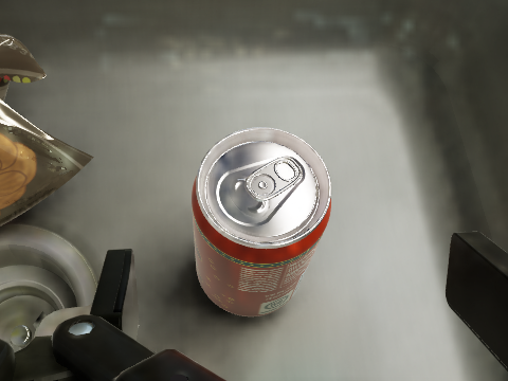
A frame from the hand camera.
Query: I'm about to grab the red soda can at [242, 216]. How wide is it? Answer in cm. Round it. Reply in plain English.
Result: A gripper closing on the red soda can at [242, 216] needs an opening of about 5 centimeters.
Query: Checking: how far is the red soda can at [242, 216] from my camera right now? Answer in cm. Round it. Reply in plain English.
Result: Seen from the camera, the red soda can at [242, 216] lies at a depth of 23 centimeters.
